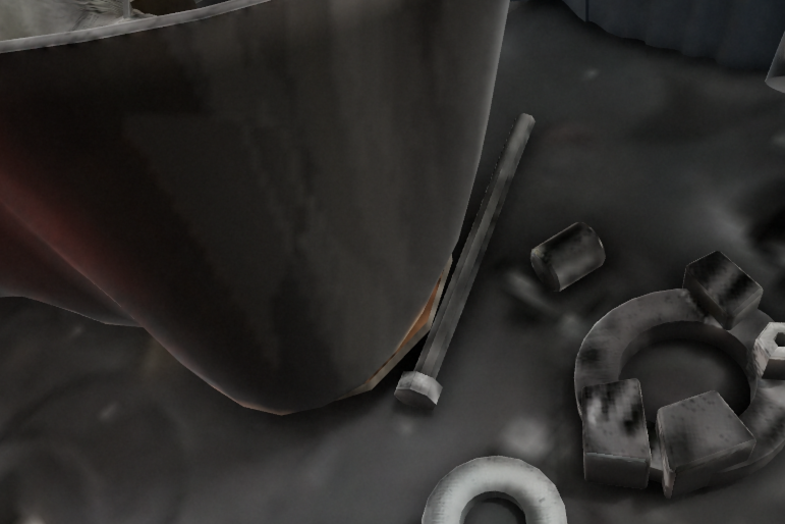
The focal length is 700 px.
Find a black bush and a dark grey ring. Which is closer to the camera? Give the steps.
Black bush: pixel (558, 271), depth: about 15.0 cm
Dark grey ring: pixel (689, 438), depth: about 12.0 cm
Comparison: 12.0 < 15.0
Closer to the camera: dark grey ring
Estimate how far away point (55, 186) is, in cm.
9.7
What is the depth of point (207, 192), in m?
0.095
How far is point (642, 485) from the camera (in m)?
0.130
